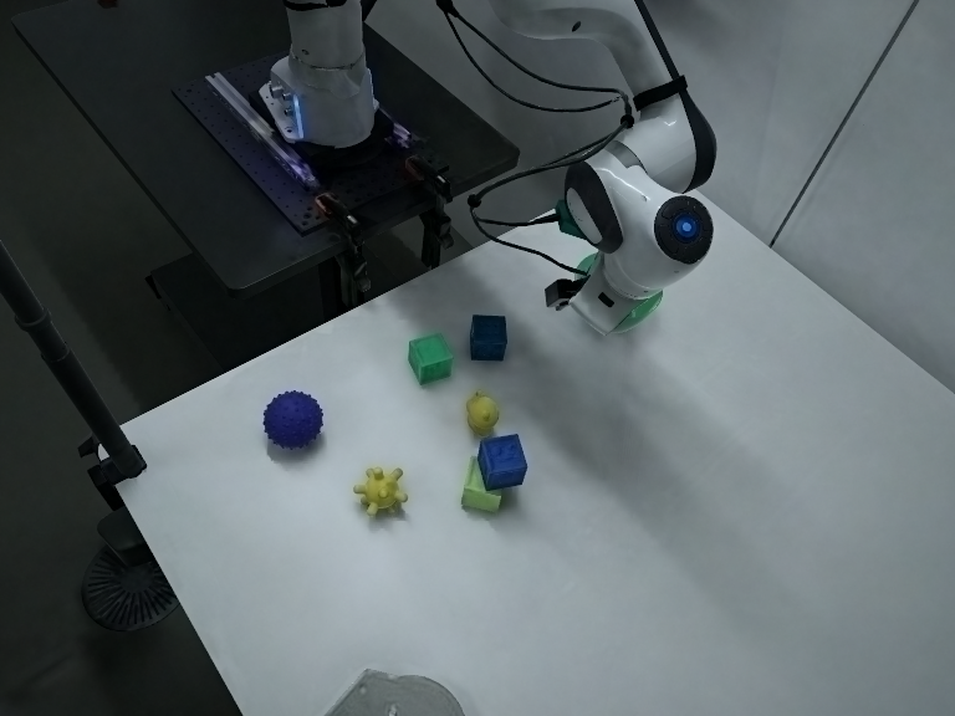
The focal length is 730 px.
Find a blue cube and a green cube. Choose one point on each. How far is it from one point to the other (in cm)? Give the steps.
Blue cube: pixel (496, 466), depth ≈ 98.6 cm
Green cube: pixel (427, 364), depth ≈ 113.5 cm
Gap in the image plane ≈ 17.1 cm
Depth gap = 113.5 - 98.6 = 14.9 cm
Straight-line distance = sqrt(gap in the image plane^2 + depth gap^2) = sqrt(17.1^2 + 14.9^2) = 22.7 cm
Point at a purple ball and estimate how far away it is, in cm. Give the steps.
Position in the image: (300, 418)
Edges: (268, 437), (317, 402)
Size in the image = sqrt((317 - 268)^2 + (437 - 402)^2) = 60 px
Physical size ≈ 8.3 cm
Depth = focal length * physical size / size in the image = 730 * 8.3 / 60 = 101.0 cm
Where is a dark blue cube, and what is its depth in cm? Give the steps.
Position in the image: (481, 347)
Edges: (487, 360), (489, 315)
Size in the image = sqrt((489 - 487)^2 + (360 - 315)^2) = 45 px
Physical size ≈ 7.3 cm
Depth = focal length * physical size / size in the image = 730 * 7.3 / 45 = 118.4 cm
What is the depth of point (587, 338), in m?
1.267
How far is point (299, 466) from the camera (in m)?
1.071
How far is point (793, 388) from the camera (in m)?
1.250
